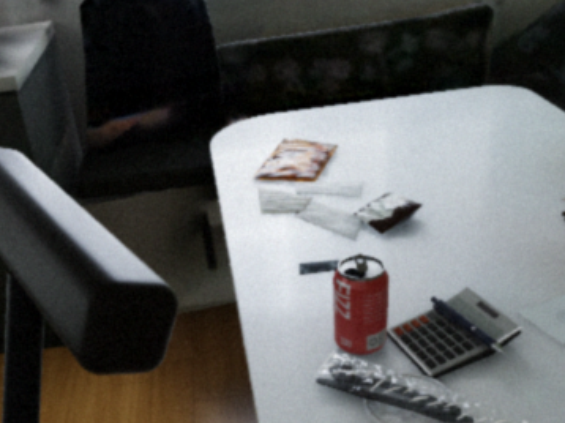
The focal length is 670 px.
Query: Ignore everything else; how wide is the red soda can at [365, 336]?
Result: roughly 6.6 cm
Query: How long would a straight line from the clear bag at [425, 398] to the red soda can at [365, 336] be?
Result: roughly 11.1 cm
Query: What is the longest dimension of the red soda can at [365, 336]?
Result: roughly 13.1 cm
